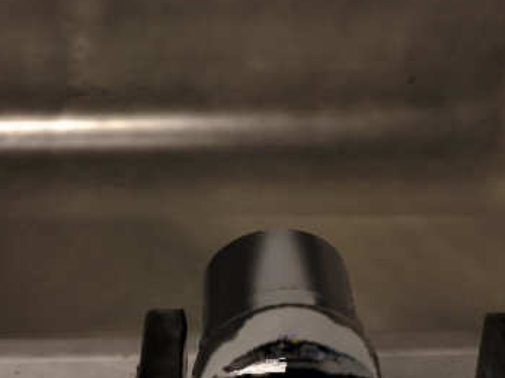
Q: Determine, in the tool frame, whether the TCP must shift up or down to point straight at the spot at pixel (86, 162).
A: down
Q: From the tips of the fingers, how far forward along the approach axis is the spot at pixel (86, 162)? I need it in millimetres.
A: 249 millimetres
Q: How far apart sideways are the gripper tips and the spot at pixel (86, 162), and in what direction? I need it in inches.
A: 2.9 inches left
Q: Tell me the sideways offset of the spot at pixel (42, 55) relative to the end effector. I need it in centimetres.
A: 9.2 centimetres left
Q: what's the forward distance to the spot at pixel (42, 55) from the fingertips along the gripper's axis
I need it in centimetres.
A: 25.0 centimetres
